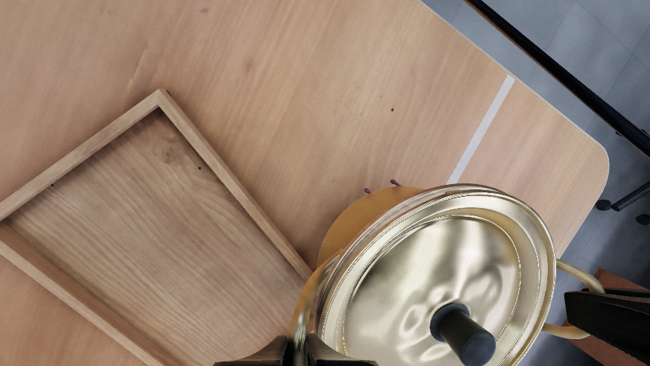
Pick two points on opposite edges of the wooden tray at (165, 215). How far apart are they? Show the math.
Physical span: about 16.1 cm
Edge pixels: (82, 315), (243, 186)
Apparent span = sqrt((243 - 82)^2 + (315 - 186)^2) = 206 px
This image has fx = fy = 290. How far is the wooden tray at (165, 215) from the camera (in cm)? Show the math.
Depth = focal length * physical span / apparent span = 290 * 16.1 / 206 = 22.7 cm
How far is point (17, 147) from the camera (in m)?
0.210
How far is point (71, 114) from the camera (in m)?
0.213
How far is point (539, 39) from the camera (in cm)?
115.3
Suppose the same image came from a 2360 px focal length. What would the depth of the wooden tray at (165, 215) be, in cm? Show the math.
Depth = focal length * physical span / apparent span = 2360 * 16.1 / 206 = 184.4 cm
